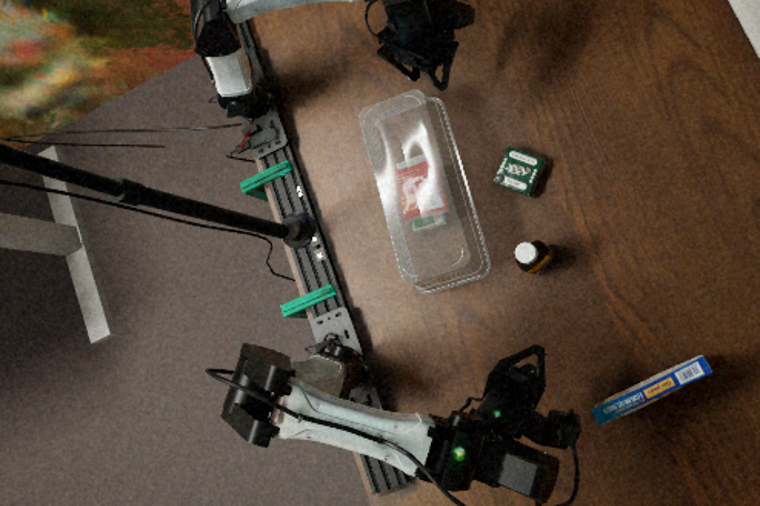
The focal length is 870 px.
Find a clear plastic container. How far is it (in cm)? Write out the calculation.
Pixel: (408, 134)
Opposite edges: (396, 97), (451, 287)
Size in pixels = sqrt((451 - 396)^2 + (287 - 97)^2) = 198 px
Real size ≈ 31.5 cm
Depth = focal length * real size / size in pixels = 870 * 31.5 / 198 = 138.4 cm
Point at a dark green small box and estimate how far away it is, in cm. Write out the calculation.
Pixel: (516, 177)
Opposite edges: (500, 163), (538, 178)
Size in pixels = sqrt((538 - 500)^2 + (178 - 163)^2) = 41 px
Real size ≈ 6.5 cm
Depth = focal length * real size / size in pixels = 870 * 6.5 / 41 = 137.9 cm
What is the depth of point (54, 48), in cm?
227.2
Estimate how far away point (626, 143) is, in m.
1.340
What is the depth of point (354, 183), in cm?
148.8
